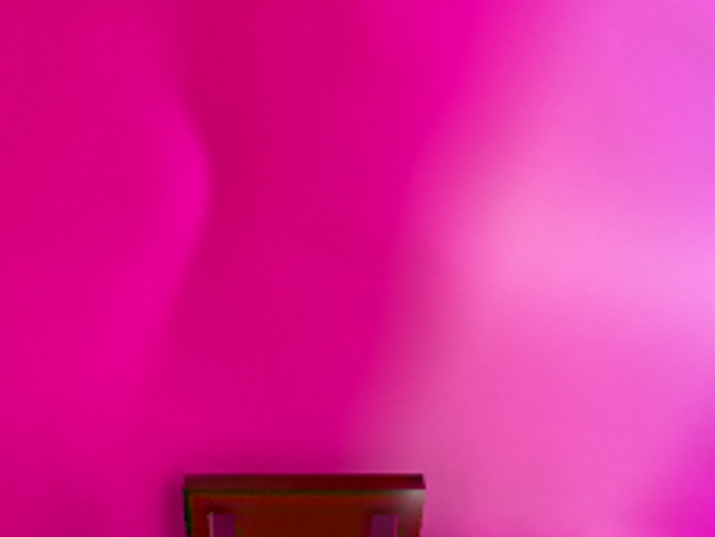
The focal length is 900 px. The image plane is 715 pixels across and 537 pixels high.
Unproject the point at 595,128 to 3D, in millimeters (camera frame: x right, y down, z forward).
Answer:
(22, -13, 86)

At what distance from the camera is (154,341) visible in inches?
3.77

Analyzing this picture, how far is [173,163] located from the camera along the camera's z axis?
8.4cm

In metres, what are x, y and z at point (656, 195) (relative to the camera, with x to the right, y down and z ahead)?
(0.029, -0.007, 0.090)

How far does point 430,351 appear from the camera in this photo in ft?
0.33

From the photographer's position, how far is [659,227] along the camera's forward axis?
0.09m

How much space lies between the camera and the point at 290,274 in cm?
9.2

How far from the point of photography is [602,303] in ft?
0.32

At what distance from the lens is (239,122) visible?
3.25 inches

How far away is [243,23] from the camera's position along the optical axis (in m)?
0.08

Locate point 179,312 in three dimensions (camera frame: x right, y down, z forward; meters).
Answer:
(-0.019, 0.005, 0.094)

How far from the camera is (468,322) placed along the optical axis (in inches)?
3.83
